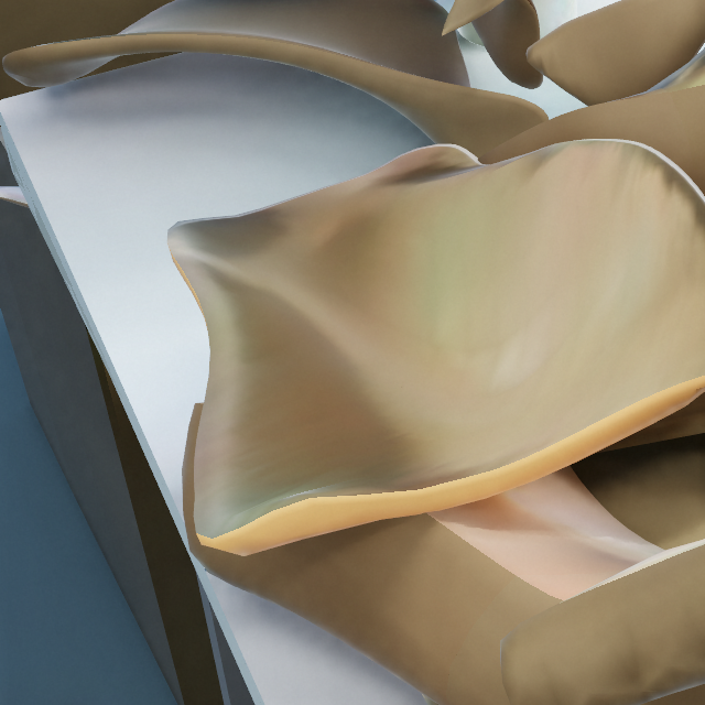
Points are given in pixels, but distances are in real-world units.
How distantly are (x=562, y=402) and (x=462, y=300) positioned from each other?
0.552ft

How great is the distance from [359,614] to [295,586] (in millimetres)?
48

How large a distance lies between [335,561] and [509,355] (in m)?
0.175

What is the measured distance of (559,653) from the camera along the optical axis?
1.079 m

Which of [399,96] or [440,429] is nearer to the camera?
[440,429]

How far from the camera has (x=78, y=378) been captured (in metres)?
2.241

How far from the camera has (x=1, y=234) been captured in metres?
2.421

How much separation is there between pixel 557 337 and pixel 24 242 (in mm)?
1004

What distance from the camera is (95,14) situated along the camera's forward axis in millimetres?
2597

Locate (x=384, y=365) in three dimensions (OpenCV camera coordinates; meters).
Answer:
(0.018, 0.007, 1.355)

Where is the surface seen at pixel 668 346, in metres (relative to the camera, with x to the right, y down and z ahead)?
(0.161, -0.003, 1.277)

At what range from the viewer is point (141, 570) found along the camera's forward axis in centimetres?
229.2

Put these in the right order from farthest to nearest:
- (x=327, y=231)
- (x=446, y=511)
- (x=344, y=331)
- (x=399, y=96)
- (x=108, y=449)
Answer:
(x=108, y=449) > (x=399, y=96) > (x=327, y=231) > (x=344, y=331) > (x=446, y=511)

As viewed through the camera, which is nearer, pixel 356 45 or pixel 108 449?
pixel 356 45

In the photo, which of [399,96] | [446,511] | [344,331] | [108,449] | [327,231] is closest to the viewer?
[446,511]

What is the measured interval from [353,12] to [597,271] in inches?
20.93

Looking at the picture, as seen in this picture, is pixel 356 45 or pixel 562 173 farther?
pixel 356 45

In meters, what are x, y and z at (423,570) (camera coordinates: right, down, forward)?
(0.035, 0.107, 1.229)

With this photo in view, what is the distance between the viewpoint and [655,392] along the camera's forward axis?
1.245 metres

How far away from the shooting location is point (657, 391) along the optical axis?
1.246m

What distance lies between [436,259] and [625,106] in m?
0.144

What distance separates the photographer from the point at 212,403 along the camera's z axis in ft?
4.068

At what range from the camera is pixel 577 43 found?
5.202 ft
